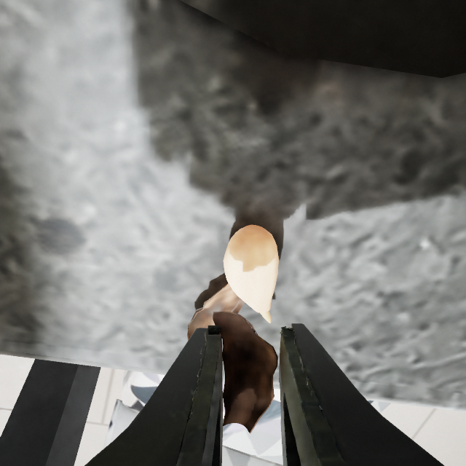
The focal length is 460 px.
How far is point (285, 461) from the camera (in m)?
0.085
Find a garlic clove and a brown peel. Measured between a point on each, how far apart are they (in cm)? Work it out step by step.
Garlic clove: pixel (255, 250), depth ~ 11.5 cm
Brown peel: pixel (251, 370), depth ~ 9.8 cm
Offset across the image ~ 2.5 cm
Depth offset = 11.5 - 9.8 = 1.7 cm
Distance = sqrt(offset across the image**2 + depth offset**2) = sqrt(2.5**2 + 1.7**2) = 3.0 cm
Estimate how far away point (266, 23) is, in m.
0.095
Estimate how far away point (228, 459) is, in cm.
70.5
